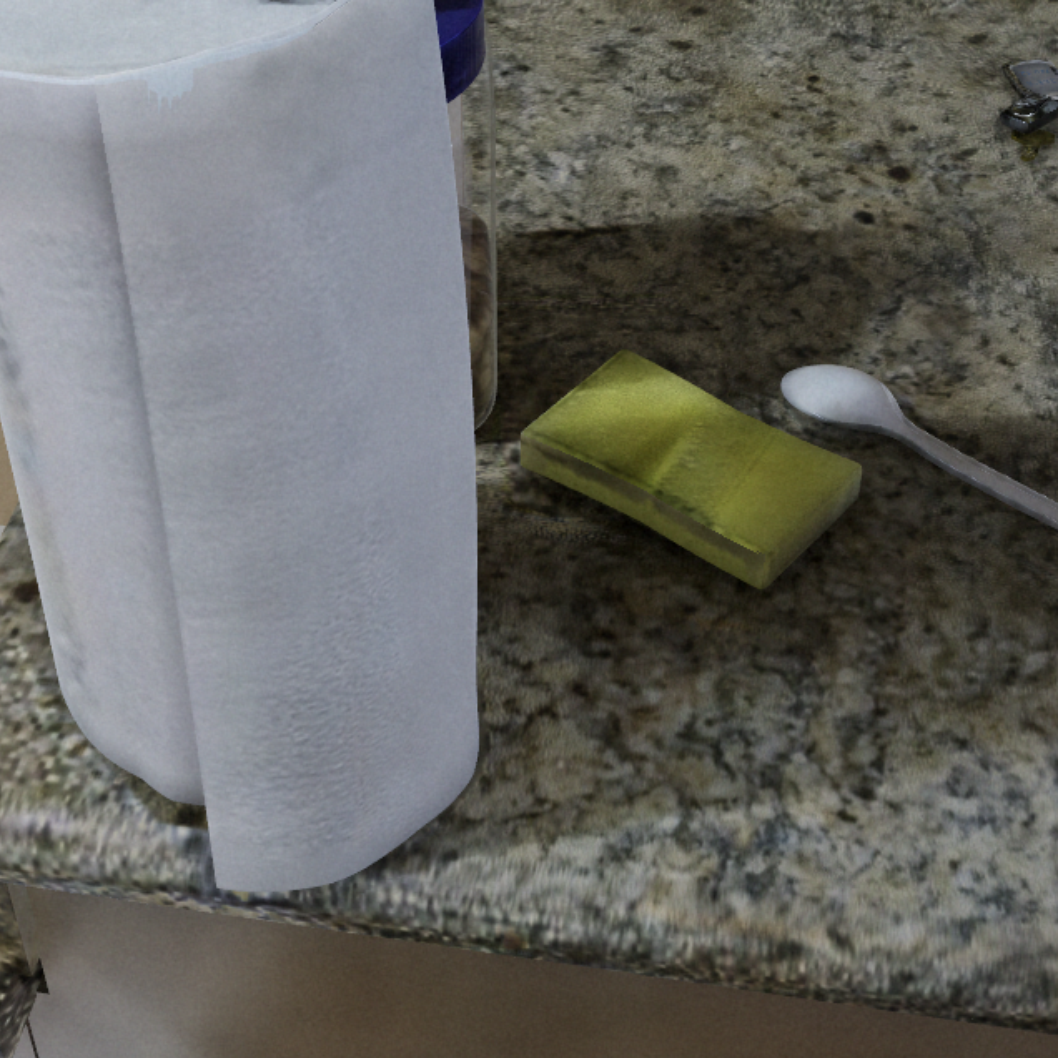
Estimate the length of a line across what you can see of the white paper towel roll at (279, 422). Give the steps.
Physical size ≈ 14.6 cm
Opposite edges: (8, 455), (472, 400)
Size in the image = √((472 - 8)² + (455 - 400)²) = 467 px
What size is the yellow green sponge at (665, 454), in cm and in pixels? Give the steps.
Physical size ≈ 11.7 cm
Opposite edges: (558, 400), (823, 533)
Size in the image = √((823 - 558)² + (533 - 400)²) = 297 px
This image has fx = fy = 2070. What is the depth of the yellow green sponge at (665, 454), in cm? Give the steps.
Depth = focal length · physical size / size in the image = 2070 · 11.7 / 297 = 81.5 cm
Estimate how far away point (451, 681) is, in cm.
68.3
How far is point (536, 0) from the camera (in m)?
1.108
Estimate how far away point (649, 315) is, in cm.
90.1
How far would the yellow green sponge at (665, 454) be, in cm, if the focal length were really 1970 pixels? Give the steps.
Depth = focal length · physical size / size in the image = 1970 · 11.7 / 297 = 77.6 cm
